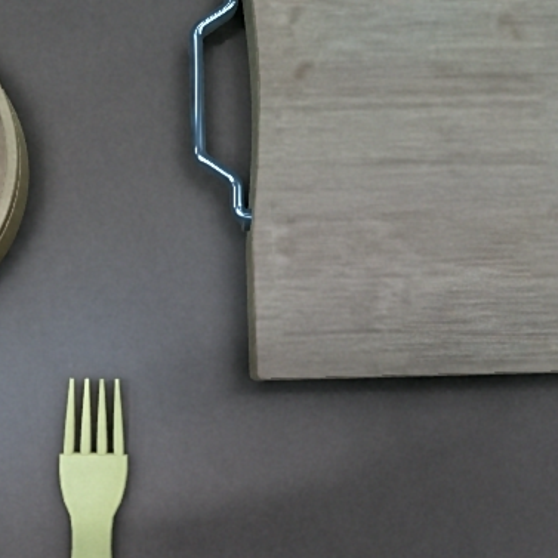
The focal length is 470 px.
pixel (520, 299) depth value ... 21.5 centimeters
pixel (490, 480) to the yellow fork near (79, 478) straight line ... 17.6 centimeters
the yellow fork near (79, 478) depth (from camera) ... 17.0 centimeters
